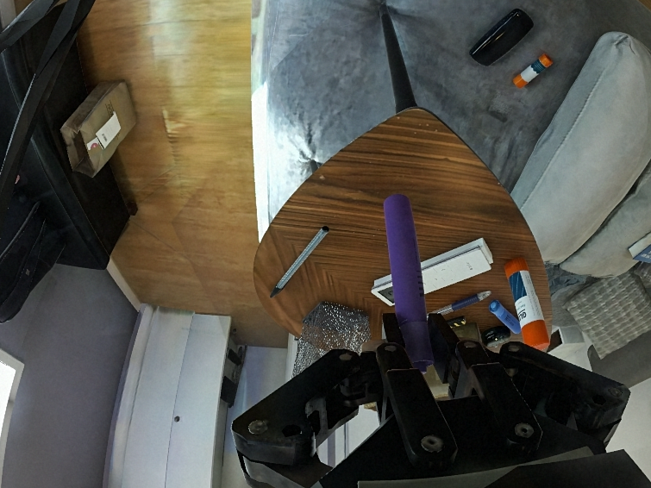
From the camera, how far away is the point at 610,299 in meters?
1.05

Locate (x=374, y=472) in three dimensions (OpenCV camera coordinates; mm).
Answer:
(11, 54, 61)

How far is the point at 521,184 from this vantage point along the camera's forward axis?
0.73 meters

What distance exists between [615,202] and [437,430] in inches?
34.35

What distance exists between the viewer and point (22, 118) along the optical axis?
0.04m

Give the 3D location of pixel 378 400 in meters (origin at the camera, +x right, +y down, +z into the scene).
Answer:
(0.020, 0.063, 0.116)

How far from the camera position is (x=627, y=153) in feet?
1.44

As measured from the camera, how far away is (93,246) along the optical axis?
1.25 m

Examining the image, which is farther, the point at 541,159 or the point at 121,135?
the point at 121,135

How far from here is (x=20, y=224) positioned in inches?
36.38

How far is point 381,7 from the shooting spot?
1.690 ft

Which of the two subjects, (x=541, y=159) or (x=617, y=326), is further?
(x=617, y=326)

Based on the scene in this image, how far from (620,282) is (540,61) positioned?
3.832ft

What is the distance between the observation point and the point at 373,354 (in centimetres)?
12.6

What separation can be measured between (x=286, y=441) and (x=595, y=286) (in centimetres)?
165.0

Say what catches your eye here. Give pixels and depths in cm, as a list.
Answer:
- paper bag (91, 122): 88.3 cm
- white remote (451, 273): 31.4 cm
- plaid pillow (618, 320): 105.4 cm
- grey mesh pen cup (334, 309): 41.4 cm
- black case (493, 43): 48.4 cm
- long cushion (618, 144): 43.8 cm

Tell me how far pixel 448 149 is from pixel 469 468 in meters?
0.21

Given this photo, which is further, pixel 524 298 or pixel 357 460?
pixel 524 298
